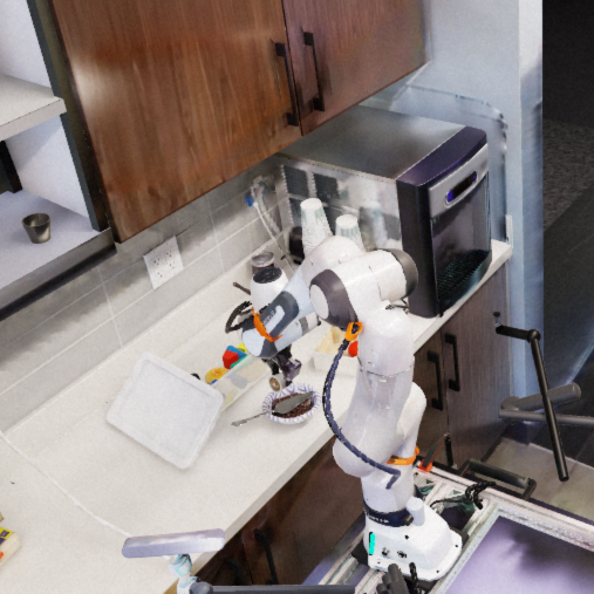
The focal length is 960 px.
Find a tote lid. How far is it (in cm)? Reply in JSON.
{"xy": [154, 400], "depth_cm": 245.5}
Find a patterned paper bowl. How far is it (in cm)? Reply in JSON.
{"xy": [274, 397], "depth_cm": 250.1}
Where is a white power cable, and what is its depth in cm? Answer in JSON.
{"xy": [63, 491], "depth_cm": 216.3}
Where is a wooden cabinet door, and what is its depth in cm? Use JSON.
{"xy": [141, 65], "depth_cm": 198.7}
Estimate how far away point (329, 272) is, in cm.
179.0
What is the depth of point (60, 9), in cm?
179.8
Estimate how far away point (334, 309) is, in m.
1.770
